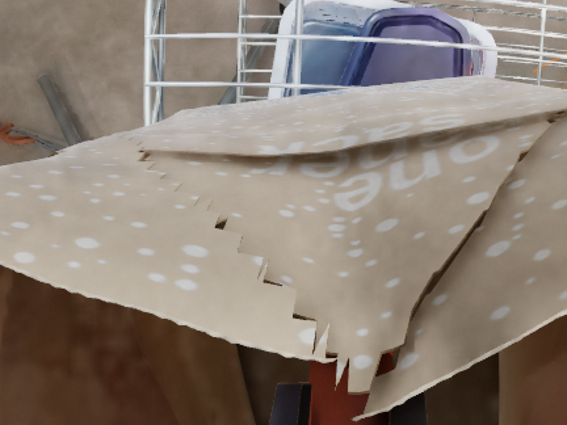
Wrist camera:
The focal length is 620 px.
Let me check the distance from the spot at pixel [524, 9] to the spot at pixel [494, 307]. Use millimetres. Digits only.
1335
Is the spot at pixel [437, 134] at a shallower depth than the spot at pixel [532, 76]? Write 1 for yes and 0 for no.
1
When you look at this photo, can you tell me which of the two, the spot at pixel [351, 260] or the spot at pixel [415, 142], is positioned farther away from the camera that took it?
spot at pixel [415, 142]
